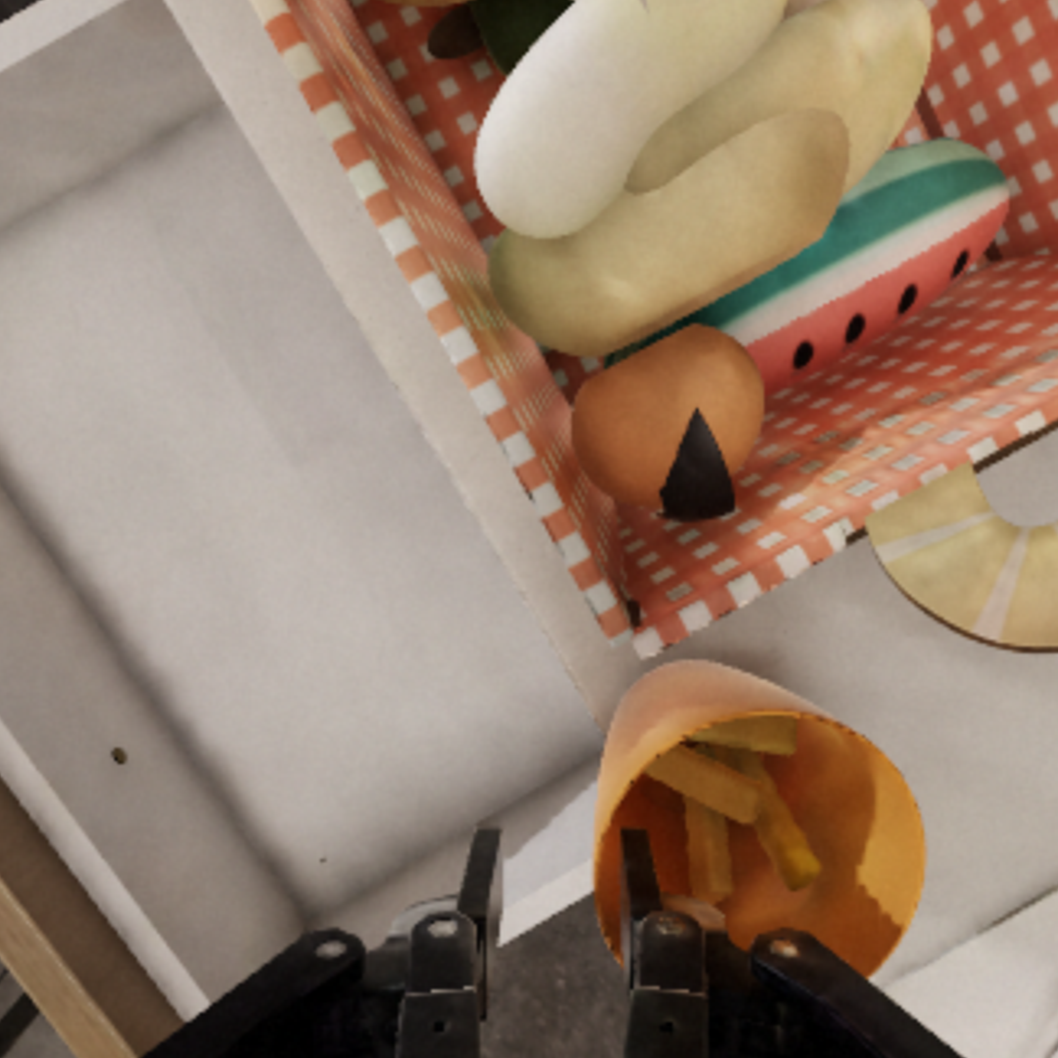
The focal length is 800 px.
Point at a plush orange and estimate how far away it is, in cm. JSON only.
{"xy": [661, 393], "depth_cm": 16.4}
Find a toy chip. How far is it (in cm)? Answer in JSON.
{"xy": [716, 778], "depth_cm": 22.4}
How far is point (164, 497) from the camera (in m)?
0.393
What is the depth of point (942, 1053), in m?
0.115
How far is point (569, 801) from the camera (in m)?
0.392
